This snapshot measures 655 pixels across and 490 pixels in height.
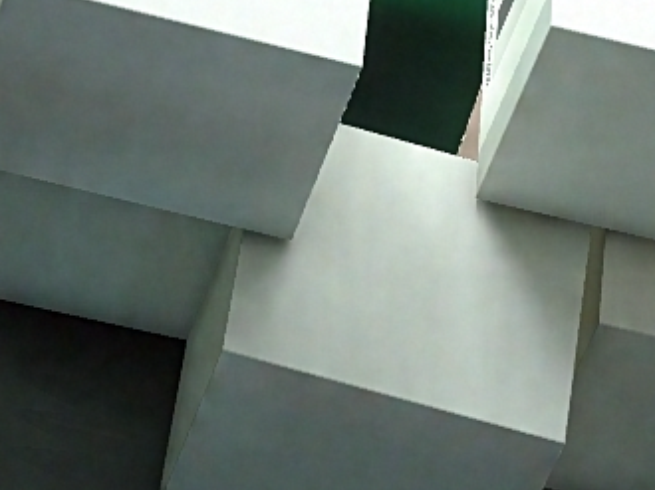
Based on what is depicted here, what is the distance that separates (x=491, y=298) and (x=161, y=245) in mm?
156

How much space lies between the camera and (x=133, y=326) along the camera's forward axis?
283.8 cm

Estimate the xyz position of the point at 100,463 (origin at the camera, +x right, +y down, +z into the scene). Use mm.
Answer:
(-102, 98, 2785)

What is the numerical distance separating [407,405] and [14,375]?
20.5cm

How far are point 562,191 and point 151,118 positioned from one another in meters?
0.205

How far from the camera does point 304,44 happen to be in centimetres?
265.0

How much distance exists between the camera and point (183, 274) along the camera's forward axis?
2809mm

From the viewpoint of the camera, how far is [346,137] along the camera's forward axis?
278.7 cm

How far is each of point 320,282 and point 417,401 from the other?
7.3cm

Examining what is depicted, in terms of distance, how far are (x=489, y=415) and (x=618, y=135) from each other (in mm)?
142

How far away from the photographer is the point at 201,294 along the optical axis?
110.97 inches

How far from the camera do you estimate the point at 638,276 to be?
2.781m

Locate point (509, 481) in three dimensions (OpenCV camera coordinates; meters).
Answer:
(0.080, 0.104, 2.729)

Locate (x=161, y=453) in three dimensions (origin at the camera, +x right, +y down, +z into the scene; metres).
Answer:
(-0.075, 0.094, 2.798)

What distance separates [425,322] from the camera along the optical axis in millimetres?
2729

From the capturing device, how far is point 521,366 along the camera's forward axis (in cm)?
272.8

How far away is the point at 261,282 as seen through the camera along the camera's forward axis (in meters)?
2.718

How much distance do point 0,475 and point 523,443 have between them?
0.238 meters
